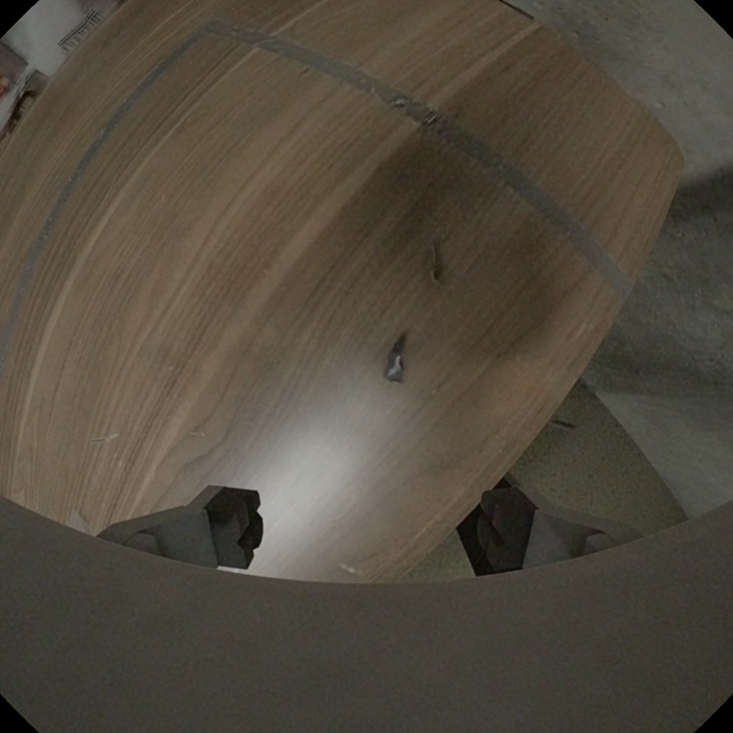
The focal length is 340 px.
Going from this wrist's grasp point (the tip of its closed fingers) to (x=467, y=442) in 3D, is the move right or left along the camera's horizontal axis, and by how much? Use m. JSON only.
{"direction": "right", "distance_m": 0.070}

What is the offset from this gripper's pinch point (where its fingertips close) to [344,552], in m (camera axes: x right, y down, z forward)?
(-0.018, 0.104, 0.148)

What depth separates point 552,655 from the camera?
0.072ft

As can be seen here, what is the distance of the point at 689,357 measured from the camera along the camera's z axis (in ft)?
1.54

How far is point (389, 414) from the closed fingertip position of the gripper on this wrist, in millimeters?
138

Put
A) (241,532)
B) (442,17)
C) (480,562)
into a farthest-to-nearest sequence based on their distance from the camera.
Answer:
(480,562), (442,17), (241,532)

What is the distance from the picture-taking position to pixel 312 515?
0.23 metres

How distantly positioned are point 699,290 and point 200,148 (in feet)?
2.21

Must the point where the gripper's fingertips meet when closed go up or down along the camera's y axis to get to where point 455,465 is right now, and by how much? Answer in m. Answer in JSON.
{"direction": "down", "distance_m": 0.029}

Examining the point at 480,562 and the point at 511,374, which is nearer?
the point at 511,374

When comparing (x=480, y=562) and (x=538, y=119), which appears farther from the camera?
(x=480, y=562)

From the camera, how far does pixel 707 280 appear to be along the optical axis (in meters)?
0.31

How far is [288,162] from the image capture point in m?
0.21

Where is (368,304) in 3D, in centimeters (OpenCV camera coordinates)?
(0.1, -4.1, 22.1)

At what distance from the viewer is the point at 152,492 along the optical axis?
23.7cm

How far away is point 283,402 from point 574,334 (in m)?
0.22

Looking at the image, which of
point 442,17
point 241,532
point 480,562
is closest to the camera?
point 241,532

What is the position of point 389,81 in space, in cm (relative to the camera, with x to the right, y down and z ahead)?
(1.8, -22.9, 20.4)

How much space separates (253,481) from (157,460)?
87mm

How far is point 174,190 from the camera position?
214mm

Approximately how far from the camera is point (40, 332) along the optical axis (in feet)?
0.74

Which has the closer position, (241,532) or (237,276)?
(241,532)

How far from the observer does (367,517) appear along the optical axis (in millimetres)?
234

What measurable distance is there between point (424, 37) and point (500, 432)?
0.34 metres

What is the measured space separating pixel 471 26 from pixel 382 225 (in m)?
0.25

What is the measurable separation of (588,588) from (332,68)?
1.081ft

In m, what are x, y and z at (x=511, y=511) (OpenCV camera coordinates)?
(0.035, 0.035, 0.071)
